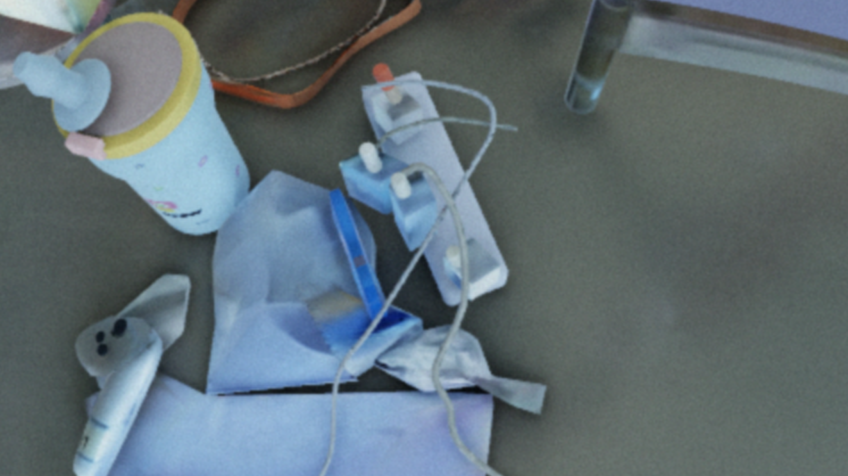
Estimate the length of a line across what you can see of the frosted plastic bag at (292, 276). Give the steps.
True size ≈ 15.3 cm
Edge pixels: (287, 386), (298, 178)
Size in the image = √((298 − 287)² + (386 − 178)²) = 208 px
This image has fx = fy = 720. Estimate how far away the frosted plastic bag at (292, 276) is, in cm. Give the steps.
Depth = focal length × true size ÷ size in the image = 720 × 15.3 ÷ 208 = 53.0 cm
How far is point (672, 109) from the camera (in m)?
0.596
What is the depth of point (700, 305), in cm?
55.7
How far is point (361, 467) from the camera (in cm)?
49.9
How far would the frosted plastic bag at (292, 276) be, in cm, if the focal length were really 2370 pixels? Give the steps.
Depth = focal length × true size ÷ size in the image = 2370 × 15.3 ÷ 208 = 174.3 cm
